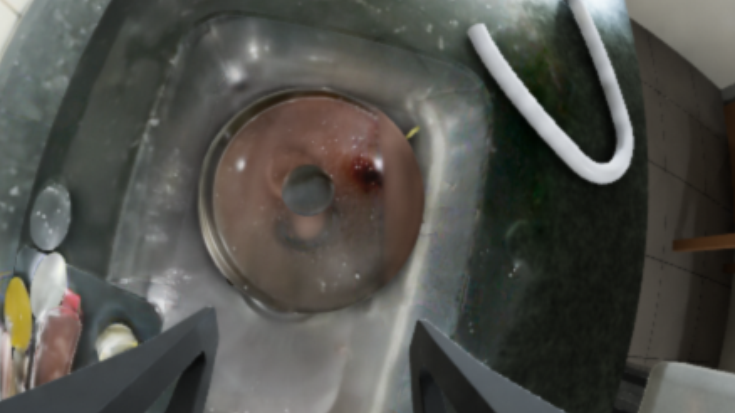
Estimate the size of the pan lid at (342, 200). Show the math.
Real size ≈ 22.9 cm
Endpoints: (196, 200), (424, 200)
Size in pixels = 424 − 196 = 228 px
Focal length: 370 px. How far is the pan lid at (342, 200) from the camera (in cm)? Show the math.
Distance = focal length × real size ÷ size in pixels = 370 × 22.9 ÷ 228 = 37.2 cm
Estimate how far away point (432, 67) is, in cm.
29.8
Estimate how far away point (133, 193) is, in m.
0.275
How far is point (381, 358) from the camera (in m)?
0.349
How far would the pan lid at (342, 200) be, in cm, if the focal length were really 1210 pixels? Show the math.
Distance = focal length × real size ÷ size in pixels = 1210 × 22.9 ÷ 228 = 121.5 cm
